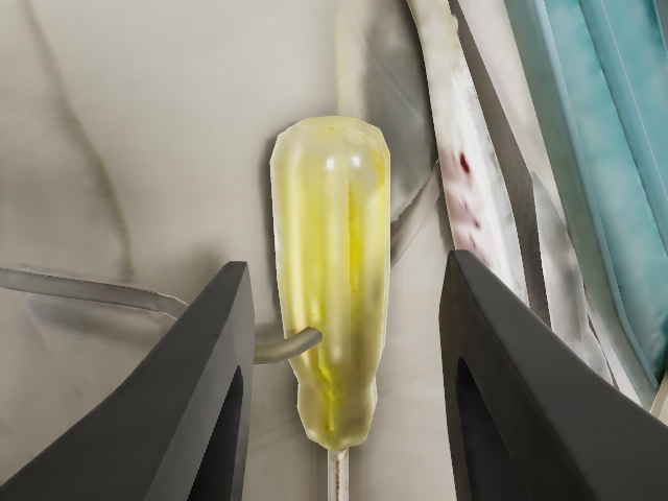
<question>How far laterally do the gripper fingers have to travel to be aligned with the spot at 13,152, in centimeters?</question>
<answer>Left 5.3 centimeters</answer>
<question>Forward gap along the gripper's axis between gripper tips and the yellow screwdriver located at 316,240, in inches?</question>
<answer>Around 0.4 inches</answer>
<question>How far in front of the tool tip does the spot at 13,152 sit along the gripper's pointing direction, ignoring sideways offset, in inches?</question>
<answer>Around 0.7 inches</answer>
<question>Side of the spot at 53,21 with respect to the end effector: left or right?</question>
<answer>Left</answer>
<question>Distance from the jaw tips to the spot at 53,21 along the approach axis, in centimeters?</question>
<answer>Around 2.9 centimeters</answer>
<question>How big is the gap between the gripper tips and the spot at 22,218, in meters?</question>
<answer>Around 0.055 meters</answer>
